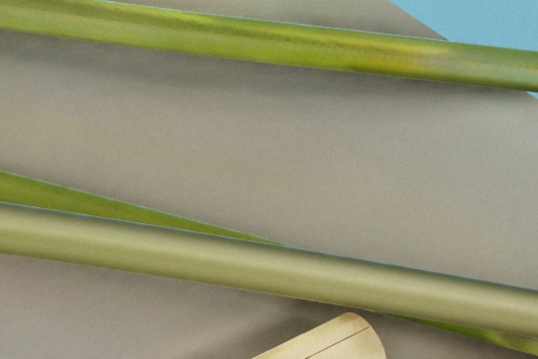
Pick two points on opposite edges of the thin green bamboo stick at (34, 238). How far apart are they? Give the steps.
True size ≈ 1.3 cm
Edge pixels: (32, 257), (39, 207)
Size in the image = √((39 - 32)² + (257 - 207)²) = 50 px
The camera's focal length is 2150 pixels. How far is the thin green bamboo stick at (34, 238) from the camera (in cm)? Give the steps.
Depth = focal length × true size / size in the image = 2150 × 1.3 / 50 = 55.9 cm
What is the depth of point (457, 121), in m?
0.63
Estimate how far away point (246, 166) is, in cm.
62.7
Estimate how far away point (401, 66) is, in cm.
62.8
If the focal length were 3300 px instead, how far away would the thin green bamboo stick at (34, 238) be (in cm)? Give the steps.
Depth = focal length × true size / size in the image = 3300 × 1.3 / 50 = 85.8 cm
